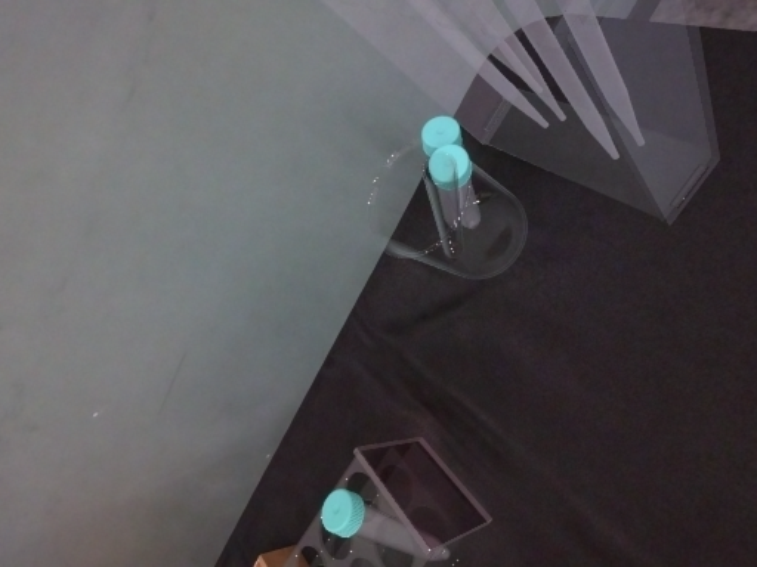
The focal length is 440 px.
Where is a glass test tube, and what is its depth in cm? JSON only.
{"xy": [444, 172], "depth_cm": 21.0}
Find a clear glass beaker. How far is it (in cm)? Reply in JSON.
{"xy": [500, 242], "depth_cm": 28.4}
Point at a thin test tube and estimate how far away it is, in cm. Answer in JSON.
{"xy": [374, 530], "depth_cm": 24.1}
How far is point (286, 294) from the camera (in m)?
0.728
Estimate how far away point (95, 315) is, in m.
0.546
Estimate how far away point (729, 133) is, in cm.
24.9
